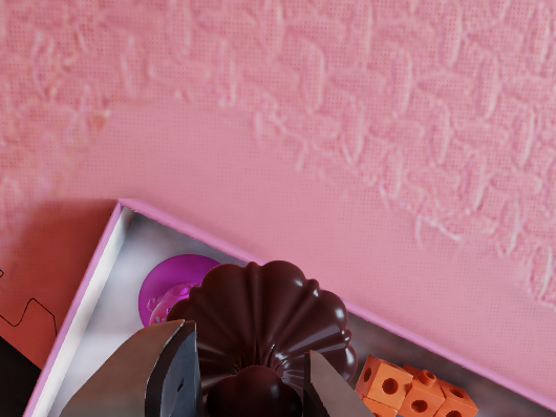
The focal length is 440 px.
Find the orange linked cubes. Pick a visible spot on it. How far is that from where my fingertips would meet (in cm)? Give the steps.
Where the fingertips would meet: pixel (256, 357), depth ≈ 12.8 cm
Orange linked cubes: pixel (427, 397), depth ≈ 23.2 cm
Forward = object depth - fingertip depth = 23.2 - 12.8 = 10.4 cm
Right of the fingertips ≈ 8.5 cm
Down from the fingertips ≈ 4.2 cm
Total distance = √(forward² + right² + down²) = √(10.4² + 8.5² + 4.2²) = 14.1 cm
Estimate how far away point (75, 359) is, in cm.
24.8
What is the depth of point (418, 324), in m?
0.25
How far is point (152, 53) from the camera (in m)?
0.21
